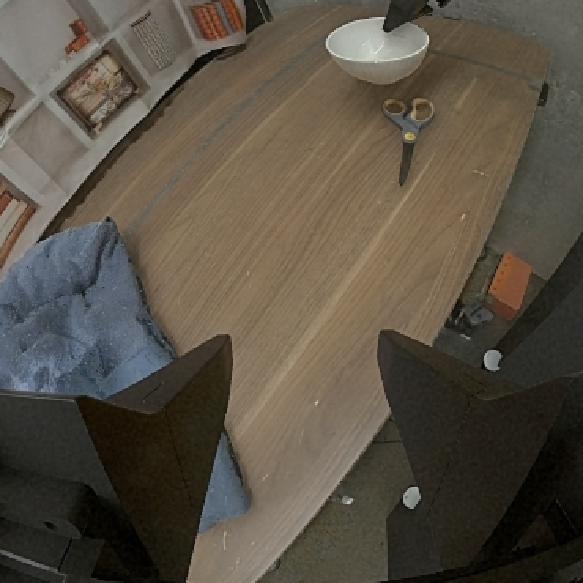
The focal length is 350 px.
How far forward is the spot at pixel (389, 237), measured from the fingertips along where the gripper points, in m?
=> The spot at pixel (389, 237) is 0.299 meters ahead.
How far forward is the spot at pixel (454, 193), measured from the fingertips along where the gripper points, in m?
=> The spot at pixel (454, 193) is 0.322 meters ahead.
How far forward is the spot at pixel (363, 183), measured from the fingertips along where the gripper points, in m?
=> The spot at pixel (363, 183) is 0.369 meters ahead.
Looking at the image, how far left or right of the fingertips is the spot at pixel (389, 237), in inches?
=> Around 4.7 inches right.
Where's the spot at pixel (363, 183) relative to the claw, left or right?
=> Right, I think.
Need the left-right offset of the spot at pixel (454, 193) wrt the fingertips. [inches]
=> 8.3 inches right or so.
